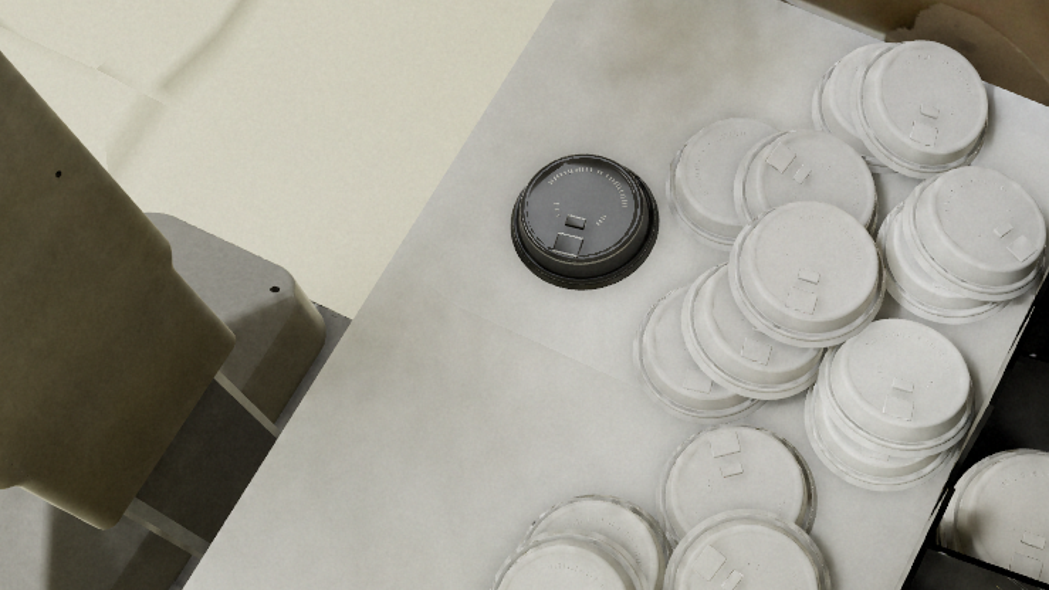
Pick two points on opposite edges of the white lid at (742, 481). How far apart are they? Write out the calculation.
Physical span ≈ 8.2 cm
Edges: (655, 490), (812, 475)
Span in pixels = √((812 − 655)² + (490 − 475)²) = 158 px
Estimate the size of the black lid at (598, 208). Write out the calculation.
Physical span ≈ 8.0 cm
Edges: (533, 273), (634, 173)
Span in pixels = √((634 − 533)² + (273 − 173)²) = 142 px
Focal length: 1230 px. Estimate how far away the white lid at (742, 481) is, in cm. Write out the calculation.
Distance from the camera = focal length × physical span ÷ span in pixels = 1230 × 8.2 ÷ 158 = 63.8 cm
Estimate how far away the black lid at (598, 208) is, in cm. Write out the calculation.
Distance from the camera = focal length × physical span ÷ span in pixels = 1230 × 8.0 ÷ 142 = 69.3 cm
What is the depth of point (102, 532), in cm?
116.9
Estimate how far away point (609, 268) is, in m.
0.683
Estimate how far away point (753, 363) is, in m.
0.635
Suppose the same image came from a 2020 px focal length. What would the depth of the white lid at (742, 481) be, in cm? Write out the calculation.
Distance from the camera = focal length × physical span ÷ span in pixels = 2020 × 8.2 ÷ 158 = 104.8 cm
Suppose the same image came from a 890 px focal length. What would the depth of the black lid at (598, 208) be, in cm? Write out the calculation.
Distance from the camera = focal length × physical span ÷ span in pixels = 890 × 8.0 ÷ 142 = 50.1 cm
